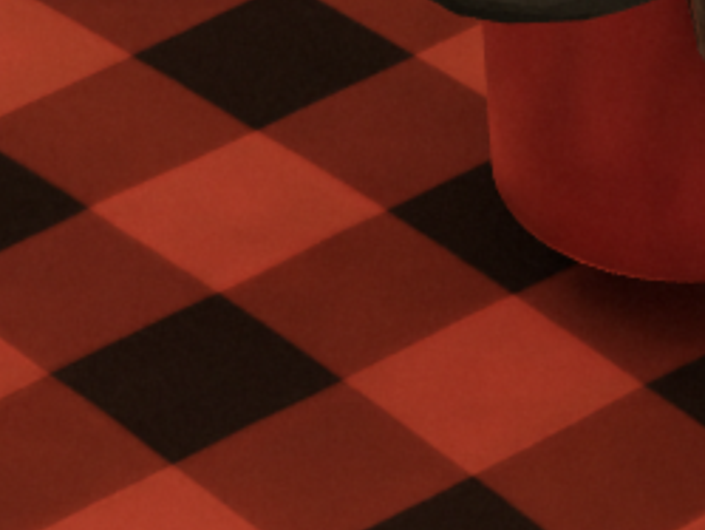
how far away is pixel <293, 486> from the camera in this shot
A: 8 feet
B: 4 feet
B

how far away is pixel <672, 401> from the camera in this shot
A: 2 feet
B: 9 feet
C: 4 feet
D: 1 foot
C

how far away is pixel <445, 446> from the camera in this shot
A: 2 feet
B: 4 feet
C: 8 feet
B

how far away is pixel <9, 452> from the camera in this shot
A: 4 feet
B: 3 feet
A

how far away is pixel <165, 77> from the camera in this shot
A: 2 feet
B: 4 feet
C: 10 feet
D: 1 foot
B

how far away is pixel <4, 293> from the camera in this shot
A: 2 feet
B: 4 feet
B

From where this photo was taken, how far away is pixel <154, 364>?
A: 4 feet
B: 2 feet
A

